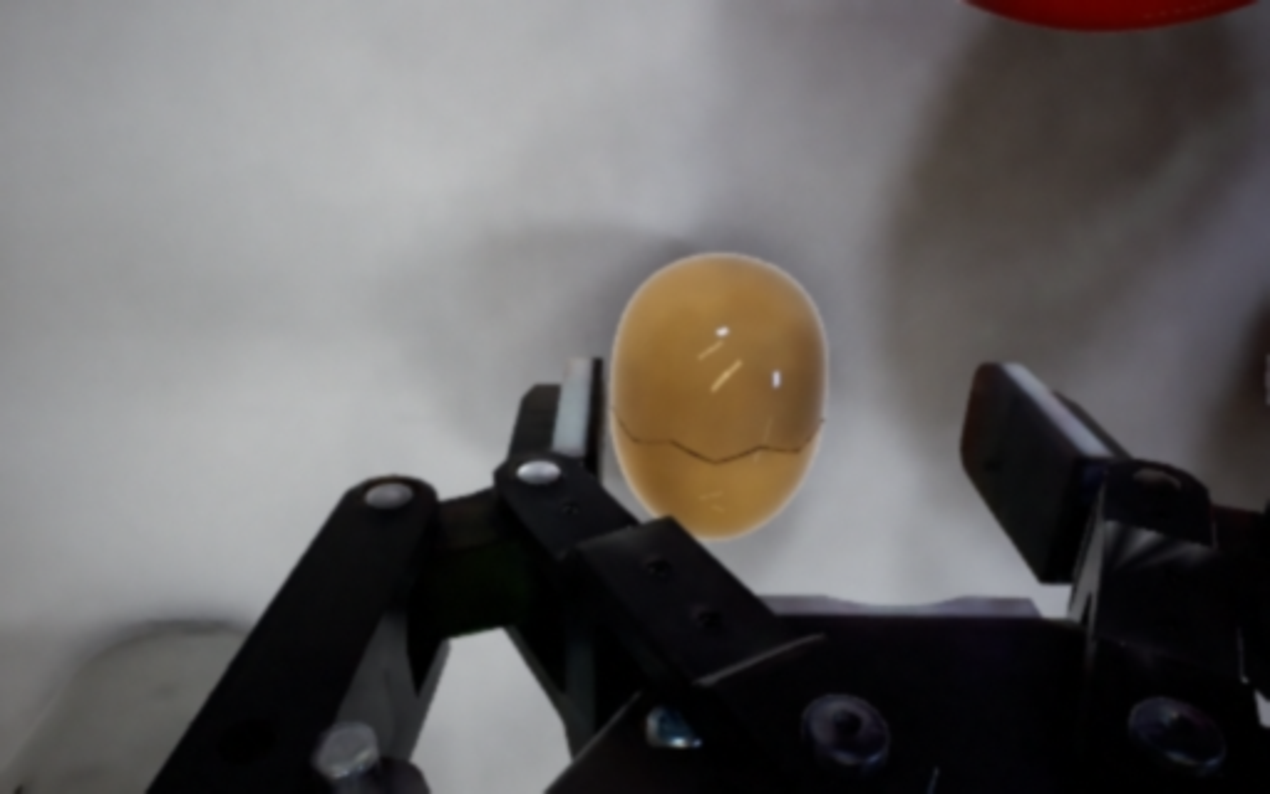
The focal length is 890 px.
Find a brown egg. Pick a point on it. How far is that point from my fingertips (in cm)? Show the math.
Where the fingertips would meet: pixel (778, 392), depth ≈ 16.8 cm
Brown egg: pixel (725, 343), depth ≈ 16.1 cm
Forward = object depth − fingertip depth = 16.1 − 16.8 = -0.7 cm
Right of the fingertips ≈ -1.1 cm
Down from the fingertips ≈ -0.9 cm
Straight-line distance = √(forward² + right² + down²) = √((-0.7)² + (-1.1)² + (-0.9)²) = 1.6 cm
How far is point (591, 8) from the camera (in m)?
0.174
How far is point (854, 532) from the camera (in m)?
0.230
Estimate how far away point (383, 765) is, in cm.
8.2
